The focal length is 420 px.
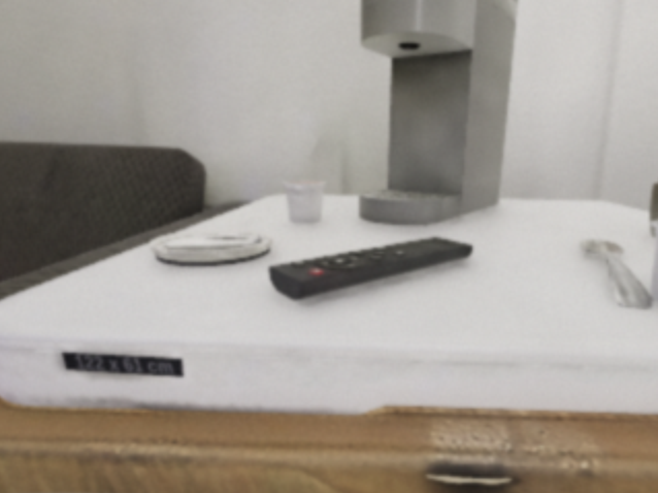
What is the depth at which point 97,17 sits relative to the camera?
3.189 ft

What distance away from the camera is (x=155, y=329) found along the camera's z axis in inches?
8.14

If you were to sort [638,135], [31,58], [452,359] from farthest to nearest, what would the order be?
[31,58], [638,135], [452,359]

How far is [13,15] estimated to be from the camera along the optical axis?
1002 mm

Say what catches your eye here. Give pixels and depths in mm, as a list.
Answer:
- silver spoon (617, 271): 249 mm
- gray coffeemaker (425, 19): 403 mm
- black remote control (306, 273): 240 mm

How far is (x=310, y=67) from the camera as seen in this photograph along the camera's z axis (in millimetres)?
918

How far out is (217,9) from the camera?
3.036 ft

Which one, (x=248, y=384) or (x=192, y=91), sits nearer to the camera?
(x=248, y=384)

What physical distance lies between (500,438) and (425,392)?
37 millimetres

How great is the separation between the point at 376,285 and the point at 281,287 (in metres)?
0.059

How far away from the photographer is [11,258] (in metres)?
0.849

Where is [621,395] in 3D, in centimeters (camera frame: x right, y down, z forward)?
(13.4, 6.7, 16.9)

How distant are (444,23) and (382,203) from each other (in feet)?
0.617

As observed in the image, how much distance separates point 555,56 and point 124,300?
3.058ft

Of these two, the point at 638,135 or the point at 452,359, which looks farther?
the point at 638,135

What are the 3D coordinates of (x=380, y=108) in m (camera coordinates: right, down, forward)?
(0.129, -0.298, 0.911)

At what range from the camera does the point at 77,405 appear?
0.700ft

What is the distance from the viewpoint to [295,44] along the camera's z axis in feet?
2.995
